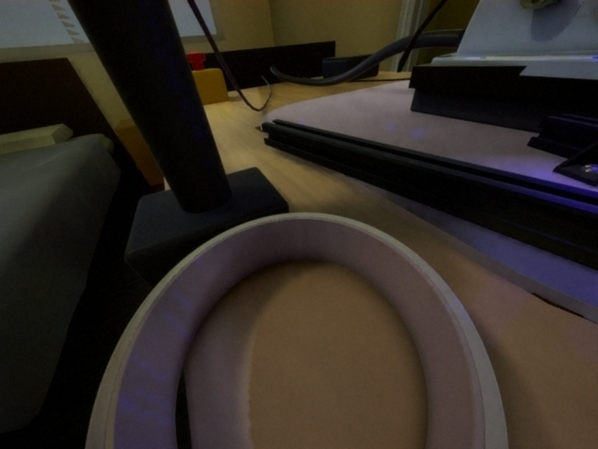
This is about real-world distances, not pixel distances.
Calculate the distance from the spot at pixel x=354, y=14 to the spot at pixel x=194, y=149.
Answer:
approximately 1.734 meters
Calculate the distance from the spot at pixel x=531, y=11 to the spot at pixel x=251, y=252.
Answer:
approximately 0.273 meters
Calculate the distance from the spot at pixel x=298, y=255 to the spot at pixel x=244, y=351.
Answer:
approximately 0.043 meters
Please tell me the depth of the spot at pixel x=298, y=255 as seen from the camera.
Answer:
approximately 0.095 meters
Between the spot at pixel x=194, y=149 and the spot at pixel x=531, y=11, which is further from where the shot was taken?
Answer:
the spot at pixel x=531, y=11
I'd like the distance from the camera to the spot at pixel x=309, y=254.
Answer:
approximately 0.094 meters
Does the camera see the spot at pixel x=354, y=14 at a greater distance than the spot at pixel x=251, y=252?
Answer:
yes
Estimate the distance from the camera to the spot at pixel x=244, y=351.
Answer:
approximately 0.069 meters
